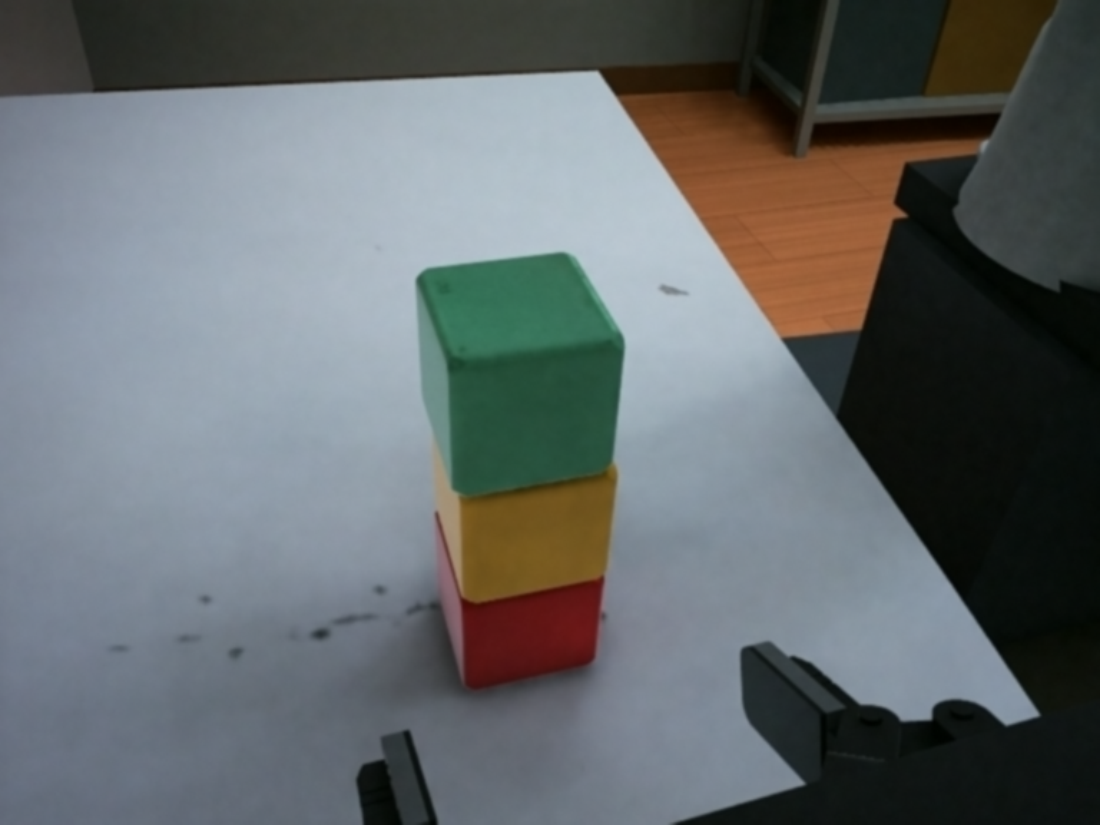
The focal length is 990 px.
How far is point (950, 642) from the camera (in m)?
0.37
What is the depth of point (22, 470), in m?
0.42
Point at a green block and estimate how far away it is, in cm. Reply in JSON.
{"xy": [522, 374], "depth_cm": 25.5}
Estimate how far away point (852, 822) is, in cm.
8.5
